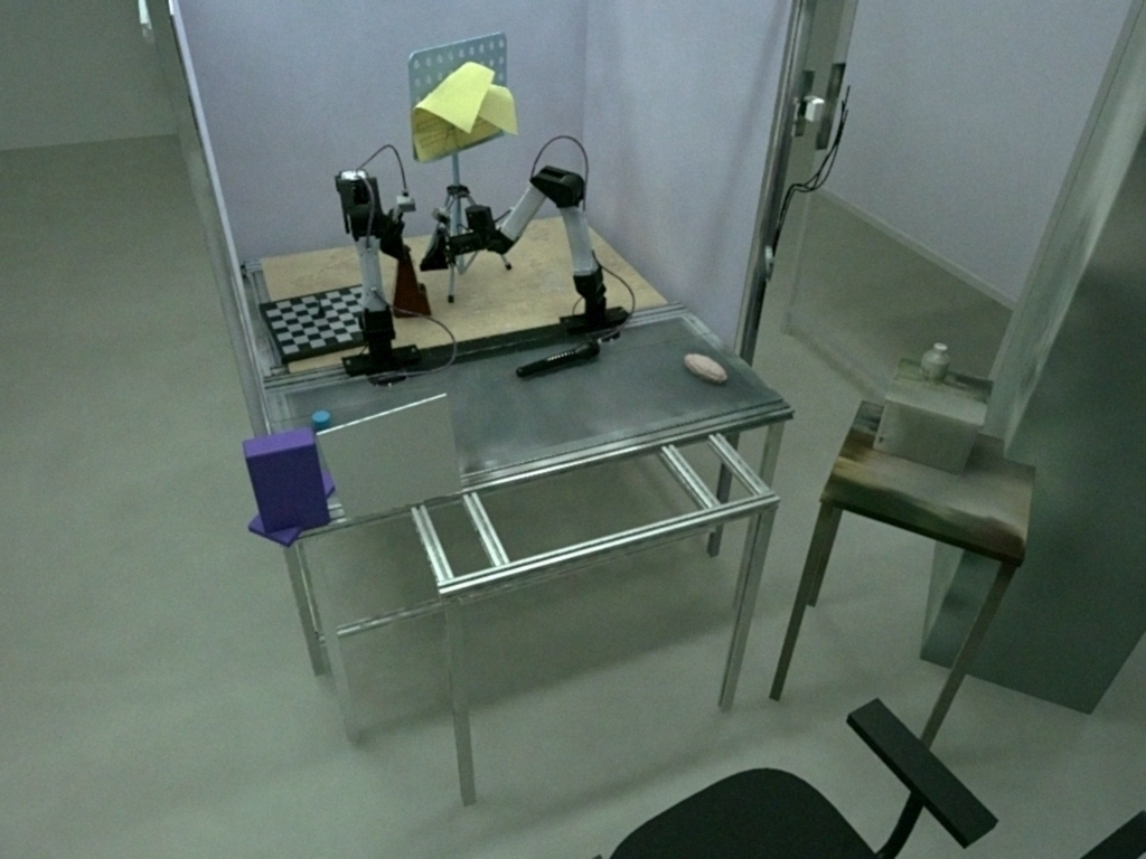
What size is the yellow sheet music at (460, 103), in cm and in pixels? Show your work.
True size ≈ 28.7 cm
Edge pixels: (415, 146), (494, 73)
Size in pixels = √((494 - 415)² + (146 - 73)²) = 108 px
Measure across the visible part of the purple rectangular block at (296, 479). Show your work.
True size ≈ 12.9 cm
Edge pixels: (253, 489), (322, 474)
Size in pixels = √((322 - 253)² + (489 - 474)²) = 71 px
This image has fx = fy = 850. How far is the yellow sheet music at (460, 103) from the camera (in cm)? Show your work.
Depth = focal length × true size / size in pixels = 850 × 28.7 / 108 = 225.9 cm
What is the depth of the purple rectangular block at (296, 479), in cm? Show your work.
Depth = focal length × true size / size in pixels = 850 × 12.9 / 71 = 154.4 cm
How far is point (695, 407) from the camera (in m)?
2.113
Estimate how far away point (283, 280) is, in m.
2.600
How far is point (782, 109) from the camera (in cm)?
192.9
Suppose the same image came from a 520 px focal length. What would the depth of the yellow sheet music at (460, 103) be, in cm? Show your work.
Depth = focal length × true size / size in pixels = 520 × 28.7 / 108 = 138.2 cm
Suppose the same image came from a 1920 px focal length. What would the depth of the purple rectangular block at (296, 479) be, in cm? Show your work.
Depth = focal length × true size / size in pixels = 1920 × 12.9 / 71 = 348.8 cm
